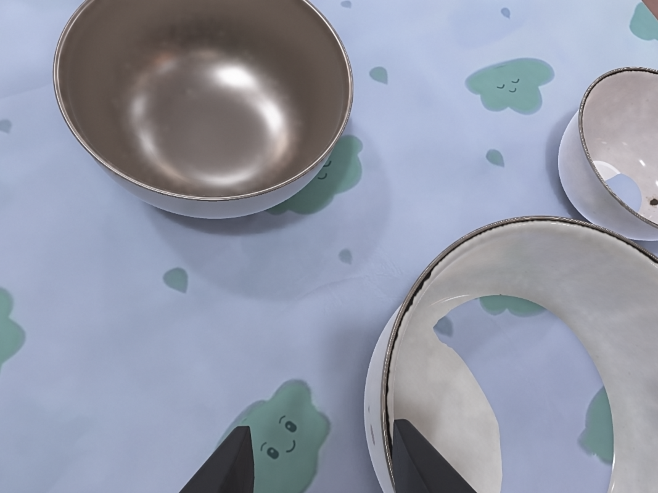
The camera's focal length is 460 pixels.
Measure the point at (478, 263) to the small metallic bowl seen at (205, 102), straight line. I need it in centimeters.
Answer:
About 17.4 centimeters.
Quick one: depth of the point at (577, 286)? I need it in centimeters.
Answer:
The camera is 23.8 centimeters from the point at (577, 286).
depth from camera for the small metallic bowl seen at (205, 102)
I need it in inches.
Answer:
10.2 inches from the camera.
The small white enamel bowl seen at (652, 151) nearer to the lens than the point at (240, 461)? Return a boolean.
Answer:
false
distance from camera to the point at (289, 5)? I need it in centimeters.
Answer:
Depth: 23.2 centimeters.
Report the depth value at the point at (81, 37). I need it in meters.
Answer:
Somewhere near 0.206 meters.
